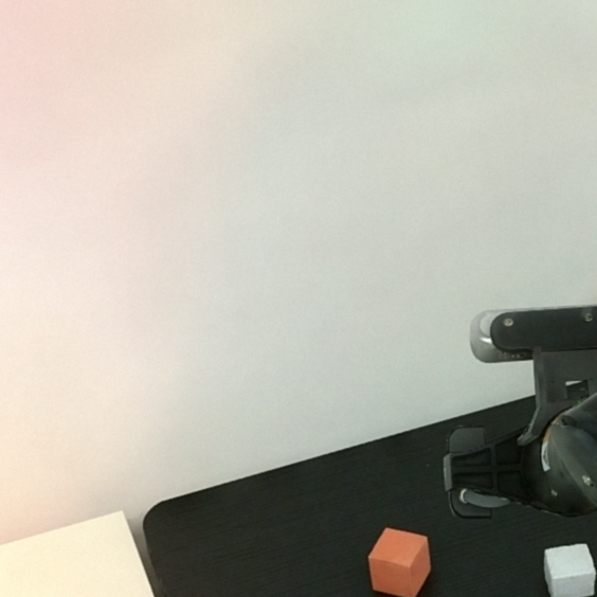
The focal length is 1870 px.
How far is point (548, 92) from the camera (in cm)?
144.6
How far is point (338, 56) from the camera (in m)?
1.36
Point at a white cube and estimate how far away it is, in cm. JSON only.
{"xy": [575, 570], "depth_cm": 140.3}
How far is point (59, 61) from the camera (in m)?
1.28
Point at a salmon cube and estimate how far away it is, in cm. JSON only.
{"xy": [411, 562], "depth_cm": 140.5}
